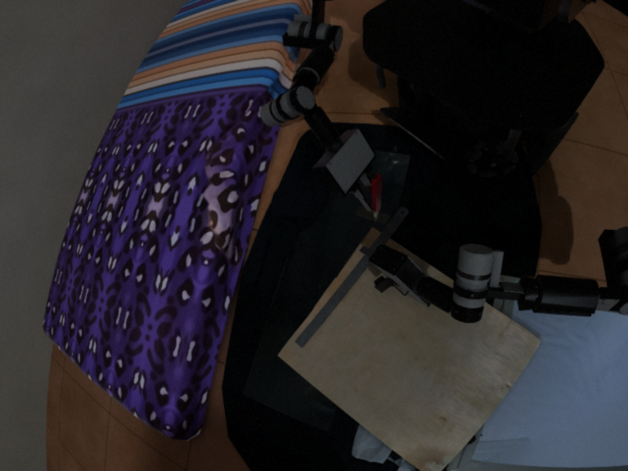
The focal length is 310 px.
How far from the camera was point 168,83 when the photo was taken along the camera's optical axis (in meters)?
1.09

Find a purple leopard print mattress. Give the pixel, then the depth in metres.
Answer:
[190,148], 0.902 metres

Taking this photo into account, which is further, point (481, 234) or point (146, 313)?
point (146, 313)

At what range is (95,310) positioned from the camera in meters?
0.84

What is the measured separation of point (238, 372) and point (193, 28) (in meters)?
1.52

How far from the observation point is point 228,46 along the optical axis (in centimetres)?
104.1

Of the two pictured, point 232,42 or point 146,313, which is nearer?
point 146,313

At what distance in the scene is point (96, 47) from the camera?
3.530 feet

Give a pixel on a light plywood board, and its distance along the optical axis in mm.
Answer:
(375, 336), 691 mm

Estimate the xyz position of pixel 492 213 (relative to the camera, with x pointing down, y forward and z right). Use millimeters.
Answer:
(-56, 705, 458)

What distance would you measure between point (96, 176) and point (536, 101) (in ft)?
4.80

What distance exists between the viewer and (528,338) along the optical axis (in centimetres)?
56.5

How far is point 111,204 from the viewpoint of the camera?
963 mm

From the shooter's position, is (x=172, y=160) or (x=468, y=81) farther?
(x=172, y=160)

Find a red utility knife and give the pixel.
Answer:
(377,199)

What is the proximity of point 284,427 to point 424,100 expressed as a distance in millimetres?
917

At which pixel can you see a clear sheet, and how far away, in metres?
(307, 266), 0.812 metres

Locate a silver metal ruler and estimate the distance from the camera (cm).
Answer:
[341,294], 75.5 cm

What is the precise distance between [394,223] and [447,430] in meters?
0.52

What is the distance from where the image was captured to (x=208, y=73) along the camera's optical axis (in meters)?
1.02

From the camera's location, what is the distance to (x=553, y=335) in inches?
21.55

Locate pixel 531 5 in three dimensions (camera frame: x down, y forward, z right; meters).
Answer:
(-0.319, 0.270, 0.301)
